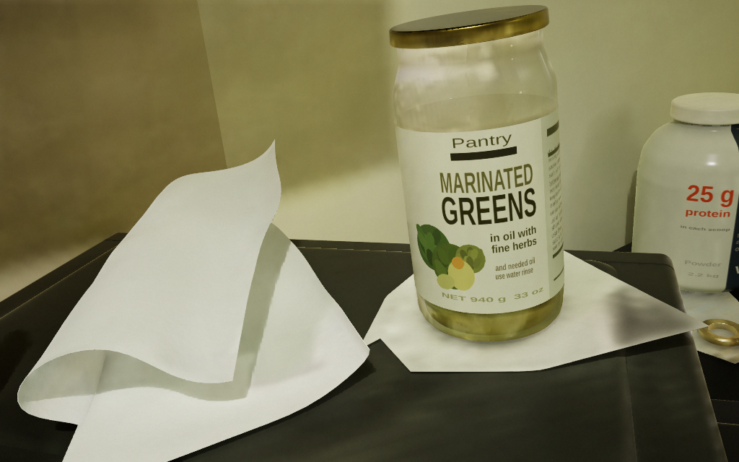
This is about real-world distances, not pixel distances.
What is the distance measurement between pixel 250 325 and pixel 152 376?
7.2 cm

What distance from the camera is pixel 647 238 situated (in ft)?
3.443

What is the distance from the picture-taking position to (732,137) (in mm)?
949

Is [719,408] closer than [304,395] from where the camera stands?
No

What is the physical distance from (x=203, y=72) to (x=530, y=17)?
0.463m

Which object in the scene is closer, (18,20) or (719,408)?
(719,408)

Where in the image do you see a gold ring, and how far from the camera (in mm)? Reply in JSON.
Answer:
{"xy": [712, 325], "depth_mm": 928}

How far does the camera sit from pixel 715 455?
0.287 m

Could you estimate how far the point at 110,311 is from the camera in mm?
340

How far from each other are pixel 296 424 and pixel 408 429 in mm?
57

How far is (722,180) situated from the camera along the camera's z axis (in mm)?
943

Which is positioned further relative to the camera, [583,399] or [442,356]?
[442,356]

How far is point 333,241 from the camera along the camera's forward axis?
557 millimetres

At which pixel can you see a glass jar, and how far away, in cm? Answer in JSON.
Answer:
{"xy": [496, 122], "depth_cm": 32.3}

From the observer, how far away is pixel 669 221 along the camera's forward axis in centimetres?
100.3

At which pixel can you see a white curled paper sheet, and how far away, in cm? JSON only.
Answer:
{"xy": [138, 378], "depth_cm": 37.0}

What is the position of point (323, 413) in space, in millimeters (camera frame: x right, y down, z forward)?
(-24, 95, 335)

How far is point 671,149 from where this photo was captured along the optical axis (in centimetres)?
98.4

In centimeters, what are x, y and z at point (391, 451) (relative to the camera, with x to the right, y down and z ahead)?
(1.0, 10.4, 30.4)

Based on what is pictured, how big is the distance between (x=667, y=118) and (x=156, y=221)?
1067 mm
